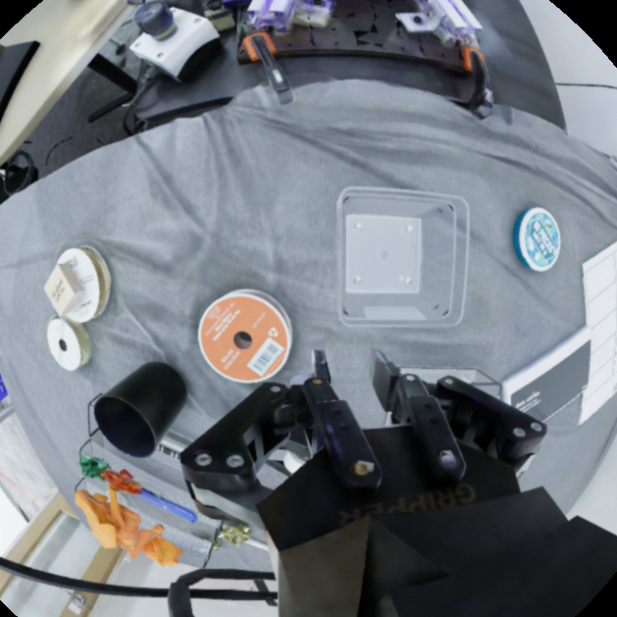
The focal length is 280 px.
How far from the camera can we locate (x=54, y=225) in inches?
10.95

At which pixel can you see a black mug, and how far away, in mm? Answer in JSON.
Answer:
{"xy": [136, 396], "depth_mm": 232}

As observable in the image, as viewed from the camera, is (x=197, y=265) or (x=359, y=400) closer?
(x=197, y=265)

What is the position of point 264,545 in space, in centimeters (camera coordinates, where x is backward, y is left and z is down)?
(-40.9, 8.2, 46.7)

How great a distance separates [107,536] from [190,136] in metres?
0.571

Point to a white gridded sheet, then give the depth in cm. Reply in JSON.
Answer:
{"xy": [609, 283], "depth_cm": 27.4}

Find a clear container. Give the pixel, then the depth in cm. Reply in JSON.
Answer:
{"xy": [398, 281], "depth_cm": 26.5}

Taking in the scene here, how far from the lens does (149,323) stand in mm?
308

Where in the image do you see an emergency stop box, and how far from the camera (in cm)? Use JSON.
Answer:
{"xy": [184, 53], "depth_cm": 19.3}

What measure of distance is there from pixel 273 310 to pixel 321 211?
0.368ft

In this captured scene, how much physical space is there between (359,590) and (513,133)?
407mm

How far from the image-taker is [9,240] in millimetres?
281

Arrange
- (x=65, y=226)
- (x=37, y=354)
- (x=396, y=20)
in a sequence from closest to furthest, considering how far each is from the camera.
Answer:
(x=396, y=20), (x=65, y=226), (x=37, y=354)

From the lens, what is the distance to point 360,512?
57 millimetres

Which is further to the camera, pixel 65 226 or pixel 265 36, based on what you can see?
pixel 65 226

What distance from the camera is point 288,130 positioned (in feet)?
0.832

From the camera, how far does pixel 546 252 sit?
0.841 ft

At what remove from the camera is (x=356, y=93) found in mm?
229

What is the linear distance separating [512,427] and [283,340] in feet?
0.744

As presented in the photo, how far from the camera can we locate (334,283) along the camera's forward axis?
11.59 inches

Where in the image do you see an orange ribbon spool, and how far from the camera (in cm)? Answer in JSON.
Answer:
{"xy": [223, 342], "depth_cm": 28.4}

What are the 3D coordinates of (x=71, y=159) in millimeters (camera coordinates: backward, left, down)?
(-885, 1146, -753)

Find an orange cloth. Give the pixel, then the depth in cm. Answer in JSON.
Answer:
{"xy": [105, 527], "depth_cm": 24.3}
